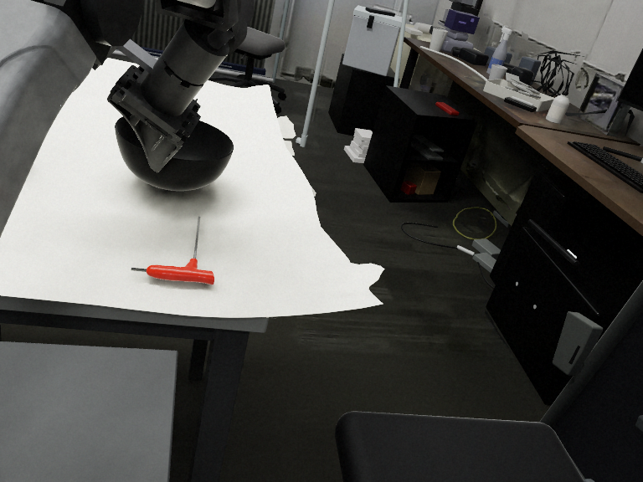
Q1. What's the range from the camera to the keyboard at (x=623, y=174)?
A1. About 2.02 metres

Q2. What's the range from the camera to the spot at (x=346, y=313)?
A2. About 2.14 metres

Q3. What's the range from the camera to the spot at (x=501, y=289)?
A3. About 2.29 metres

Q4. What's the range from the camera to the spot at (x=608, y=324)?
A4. About 1.77 metres

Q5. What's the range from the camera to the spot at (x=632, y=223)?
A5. About 1.70 metres

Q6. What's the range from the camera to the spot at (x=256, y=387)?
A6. About 1.71 metres

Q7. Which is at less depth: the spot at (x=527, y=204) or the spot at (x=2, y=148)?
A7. The spot at (x=2, y=148)

